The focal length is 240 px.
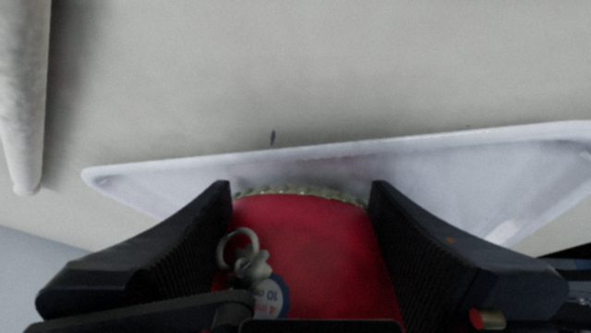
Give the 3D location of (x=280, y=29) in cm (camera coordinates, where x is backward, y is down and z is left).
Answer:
(-6.9, -3.9, 0.4)

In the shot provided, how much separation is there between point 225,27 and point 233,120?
0.041m

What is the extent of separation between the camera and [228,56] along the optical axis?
0.079 m

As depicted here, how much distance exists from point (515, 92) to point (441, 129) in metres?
0.024

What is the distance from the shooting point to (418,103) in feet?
0.282

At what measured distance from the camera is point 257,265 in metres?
0.100

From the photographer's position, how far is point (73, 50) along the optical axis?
8.3 centimetres

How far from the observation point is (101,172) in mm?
134

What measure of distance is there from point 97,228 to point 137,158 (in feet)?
0.895

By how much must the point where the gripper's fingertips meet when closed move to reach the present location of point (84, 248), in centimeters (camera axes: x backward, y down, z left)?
(-39.5, 15.9, 45.4)

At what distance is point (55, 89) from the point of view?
0.101 m

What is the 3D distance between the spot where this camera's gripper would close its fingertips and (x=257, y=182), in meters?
0.034

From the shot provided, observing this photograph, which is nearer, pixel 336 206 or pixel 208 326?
pixel 208 326

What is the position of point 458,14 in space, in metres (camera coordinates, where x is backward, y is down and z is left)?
(-0.061, -0.038, -0.041)

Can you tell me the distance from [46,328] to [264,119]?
8.4cm

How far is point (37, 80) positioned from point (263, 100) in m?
0.077

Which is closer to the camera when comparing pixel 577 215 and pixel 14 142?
pixel 14 142

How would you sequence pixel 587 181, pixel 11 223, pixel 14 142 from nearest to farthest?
pixel 587 181 < pixel 14 142 < pixel 11 223

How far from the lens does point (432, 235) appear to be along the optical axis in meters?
0.078

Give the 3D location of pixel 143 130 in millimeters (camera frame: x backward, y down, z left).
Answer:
(-120, -17, 75)

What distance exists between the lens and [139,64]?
85mm

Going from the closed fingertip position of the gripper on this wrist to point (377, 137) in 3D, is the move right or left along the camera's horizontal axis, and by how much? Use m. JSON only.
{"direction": "right", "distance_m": 0.032}

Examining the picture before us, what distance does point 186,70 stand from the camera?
0.085m

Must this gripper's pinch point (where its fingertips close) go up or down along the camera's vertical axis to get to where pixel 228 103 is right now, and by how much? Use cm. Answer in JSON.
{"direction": "up", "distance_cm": 4.1}

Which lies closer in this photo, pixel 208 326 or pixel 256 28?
pixel 208 326

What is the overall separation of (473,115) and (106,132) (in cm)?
16.5

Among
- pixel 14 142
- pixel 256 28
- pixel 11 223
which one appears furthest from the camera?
pixel 11 223
